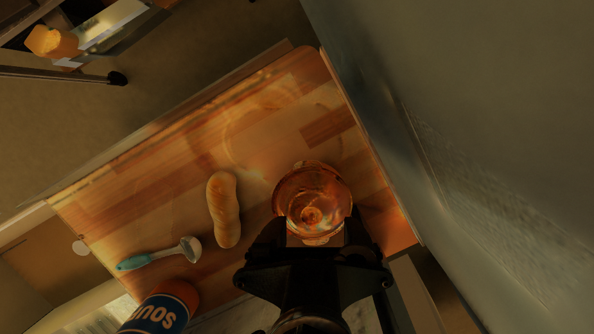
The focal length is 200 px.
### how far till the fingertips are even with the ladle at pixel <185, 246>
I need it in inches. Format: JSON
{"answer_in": 2.8}

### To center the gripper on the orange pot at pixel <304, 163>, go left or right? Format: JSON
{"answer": "left"}

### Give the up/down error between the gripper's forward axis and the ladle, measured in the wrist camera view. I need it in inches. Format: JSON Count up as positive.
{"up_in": -2.4}

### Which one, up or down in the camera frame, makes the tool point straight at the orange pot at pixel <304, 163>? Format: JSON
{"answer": "up"}

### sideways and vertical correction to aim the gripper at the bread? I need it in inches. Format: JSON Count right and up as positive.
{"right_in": -4.4, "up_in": 0.2}

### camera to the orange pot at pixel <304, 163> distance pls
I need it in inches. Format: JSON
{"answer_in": 8.5}

